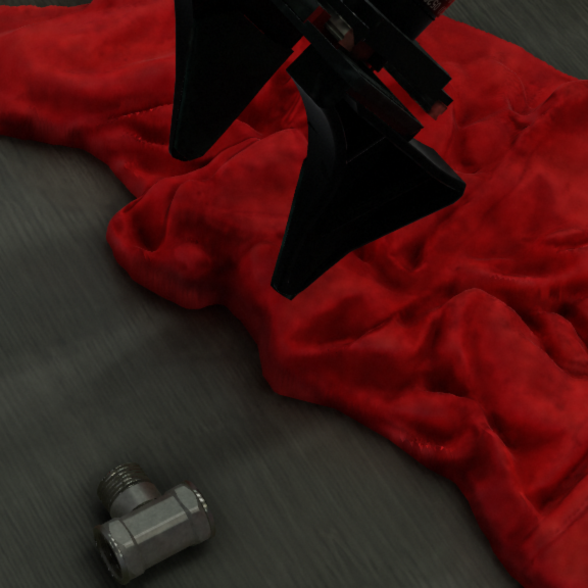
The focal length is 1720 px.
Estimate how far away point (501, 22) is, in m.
0.88
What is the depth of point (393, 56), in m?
0.60
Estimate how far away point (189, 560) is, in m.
0.68
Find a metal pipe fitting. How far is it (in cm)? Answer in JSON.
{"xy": [159, 527], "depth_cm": 66.4}
